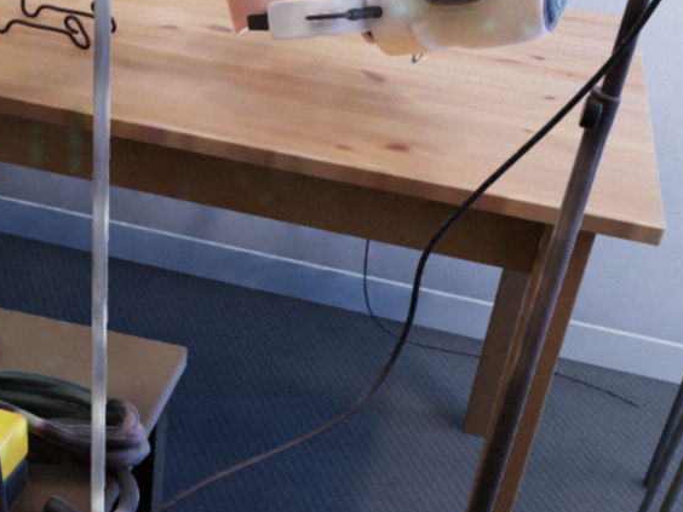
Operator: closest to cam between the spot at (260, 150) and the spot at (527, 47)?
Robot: The spot at (260, 150), I think.
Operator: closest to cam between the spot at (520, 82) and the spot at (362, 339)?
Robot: The spot at (520, 82), I think.
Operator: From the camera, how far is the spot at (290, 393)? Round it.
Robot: 191cm or so.
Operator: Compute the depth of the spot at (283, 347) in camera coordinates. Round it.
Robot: 204cm or so.
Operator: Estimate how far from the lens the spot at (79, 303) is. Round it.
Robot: It's roughly 208cm from the lens.
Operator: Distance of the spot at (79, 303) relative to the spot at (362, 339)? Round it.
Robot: Close to 57cm.
